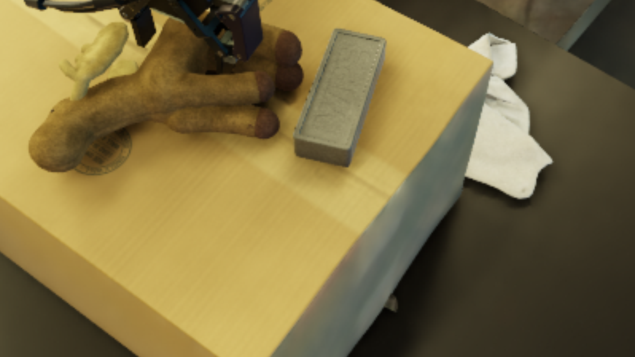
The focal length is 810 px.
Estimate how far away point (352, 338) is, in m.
0.820
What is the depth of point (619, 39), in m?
2.077
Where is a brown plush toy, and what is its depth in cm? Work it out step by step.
Pixel: (194, 99)
Edge pixels: (57, 102), (297, 62)
Size in pixels = sqrt((297 - 57)^2 + (102 - 62)^2) = 243 px
True size: about 19.9 cm
Distance from the camera = focal length * true size / size in pixels = 810 * 19.9 / 243 = 66.3 cm
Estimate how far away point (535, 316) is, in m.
0.883
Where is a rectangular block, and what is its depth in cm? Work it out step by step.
Pixel: (346, 104)
Edge pixels: (312, 87), (369, 106)
Size in pixels = sqrt((369 - 312)^2 + (106 - 87)^2) = 60 px
True size: about 5.2 cm
Distance from the camera = focal length * true size / size in pixels = 810 * 5.2 / 60 = 70.2 cm
